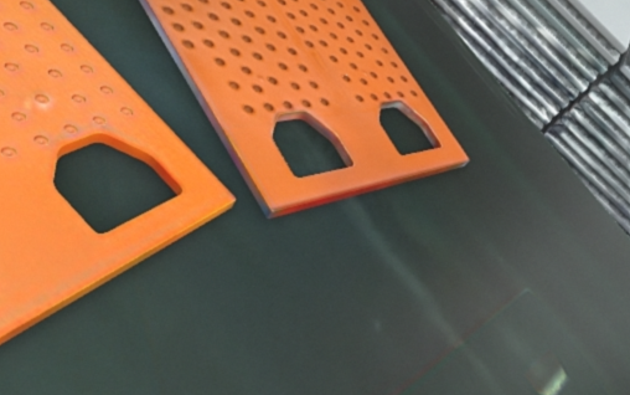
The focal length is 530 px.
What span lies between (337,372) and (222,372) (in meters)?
0.076

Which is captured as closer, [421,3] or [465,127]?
[465,127]

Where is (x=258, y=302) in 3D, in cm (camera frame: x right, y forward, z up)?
(-3.5, 34.4, -6.9)

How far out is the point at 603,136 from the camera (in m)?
1.044

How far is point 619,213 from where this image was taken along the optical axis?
110.3 cm

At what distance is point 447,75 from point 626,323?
13.35 inches

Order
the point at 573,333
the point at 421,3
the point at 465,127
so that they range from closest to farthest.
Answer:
the point at 573,333 → the point at 465,127 → the point at 421,3

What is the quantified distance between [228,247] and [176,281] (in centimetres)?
4.3

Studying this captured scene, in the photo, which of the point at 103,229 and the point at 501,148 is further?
the point at 501,148

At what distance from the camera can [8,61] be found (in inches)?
14.15

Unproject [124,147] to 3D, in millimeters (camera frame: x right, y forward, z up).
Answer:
(-118, 364, 29)

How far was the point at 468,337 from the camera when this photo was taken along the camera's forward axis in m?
0.404

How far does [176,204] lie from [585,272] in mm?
420

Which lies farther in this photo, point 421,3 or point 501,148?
point 421,3

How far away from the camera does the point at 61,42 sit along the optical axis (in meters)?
0.386

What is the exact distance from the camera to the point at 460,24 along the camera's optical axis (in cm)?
109.7

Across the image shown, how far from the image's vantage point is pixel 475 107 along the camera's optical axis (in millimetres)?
613

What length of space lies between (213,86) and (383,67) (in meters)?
0.195

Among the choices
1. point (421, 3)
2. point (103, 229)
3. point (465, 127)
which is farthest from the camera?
point (421, 3)

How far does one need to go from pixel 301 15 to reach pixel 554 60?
27.27 inches

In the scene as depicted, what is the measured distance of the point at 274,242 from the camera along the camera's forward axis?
378mm

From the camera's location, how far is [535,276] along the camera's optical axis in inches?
19.14

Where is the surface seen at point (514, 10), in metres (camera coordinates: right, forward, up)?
(0.389, 1.041, 0.356)
